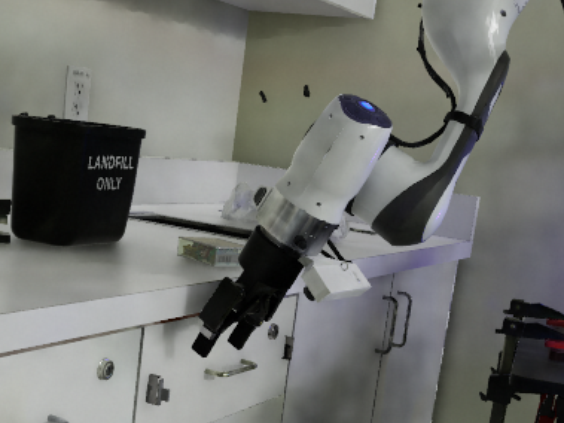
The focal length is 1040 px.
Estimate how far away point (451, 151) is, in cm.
122.3
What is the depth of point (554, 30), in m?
2.177
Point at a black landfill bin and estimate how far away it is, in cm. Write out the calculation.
Location: (57, 158)
Endpoints: (59, 245), (79, 120)
Size in the image = sqrt((79 - 59)^2 + (245 - 120)^2) = 127 px
Real size ≈ 16.8 cm
Depth = focal length * real size / size in the image = 1040 * 16.8 / 127 = 137.6 cm
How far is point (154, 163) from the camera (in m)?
2.205
